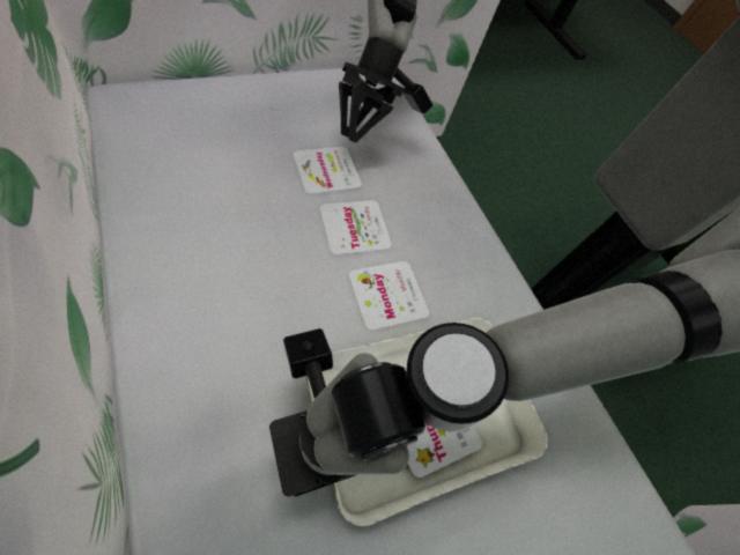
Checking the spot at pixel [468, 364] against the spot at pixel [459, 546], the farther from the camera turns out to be the spot at pixel [459, 546].
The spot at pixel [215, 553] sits 0.411 meters from the camera.
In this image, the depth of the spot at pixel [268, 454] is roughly 0.465 meters.
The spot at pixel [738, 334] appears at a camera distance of 0.262 meters.
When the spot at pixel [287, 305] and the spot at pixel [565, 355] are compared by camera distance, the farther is the spot at pixel [287, 305].
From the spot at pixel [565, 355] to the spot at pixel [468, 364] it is 0.063 meters.
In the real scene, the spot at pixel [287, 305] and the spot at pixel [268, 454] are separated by 0.190 meters, point to point.
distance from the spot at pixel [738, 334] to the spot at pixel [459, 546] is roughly 0.354 meters
